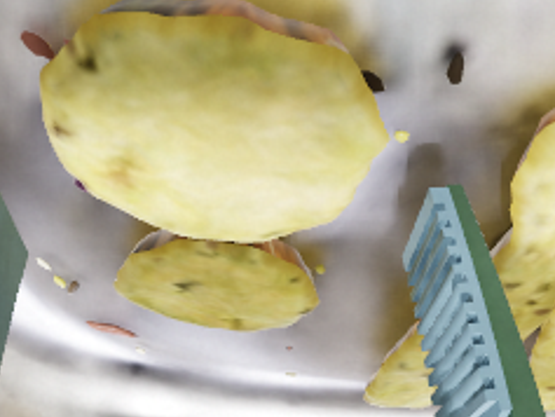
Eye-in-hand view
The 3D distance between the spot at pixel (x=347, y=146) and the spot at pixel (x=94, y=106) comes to 53mm.
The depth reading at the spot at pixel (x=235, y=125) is 108mm.
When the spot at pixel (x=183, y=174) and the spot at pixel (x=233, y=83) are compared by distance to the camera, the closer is the spot at pixel (x=233, y=83).
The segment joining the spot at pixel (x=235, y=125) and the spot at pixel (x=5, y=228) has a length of 52mm.
